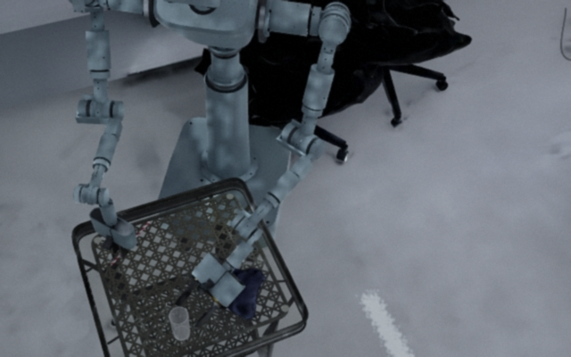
farther target (the surface at (284, 167), the surface at (291, 175)) = the surface at (284, 167)
the clear drinking glass at (177, 321) z distance from camera = 2.10m
farther from camera (the surface at (264, 64) vs the surface at (232, 41)) = the surface at (264, 64)
larger camera distance the surface at (338, 110) or the surface at (303, 8) = the surface at (338, 110)
the surface at (97, 29) camera range = 2.14m
